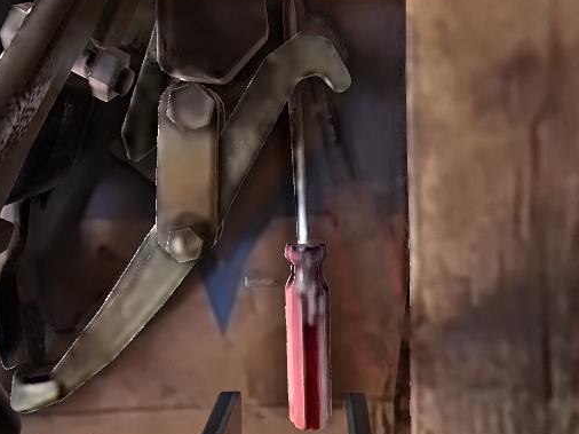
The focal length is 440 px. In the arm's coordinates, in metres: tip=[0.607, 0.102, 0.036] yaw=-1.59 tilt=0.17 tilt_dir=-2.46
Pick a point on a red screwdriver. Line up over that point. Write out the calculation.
Red screwdriver: pixel (309, 371)
Spot straight below the gripper: (287, 348)
Error right in the picture ≈ 0.009 m
Error up in the picture ≈ -0.007 m
Picture right, in the arm's axes = (cos(yaw), sin(yaw)) = (cos(-1.59), sin(-1.59)) = (-0.019, -1.000)
Picture up, in the arm's axes = (-sin(yaw), cos(yaw)) = (1.000, -0.019)
Move = error right × picture right + error up × picture up = 0.009 × (-0.019, -1.000) + (-0.007) × (1.000, -0.019) = (-0.007, -0.009) m
Target = tip + move = (0.607, 0.102) + (-0.007, -0.009) = (0.600, 0.093) m
Distance to move = √((-0.007)² + (-0.009)²) = 0.011 m
Already lined up (within 0.02 m)? 0.011 < 0.02, so yes
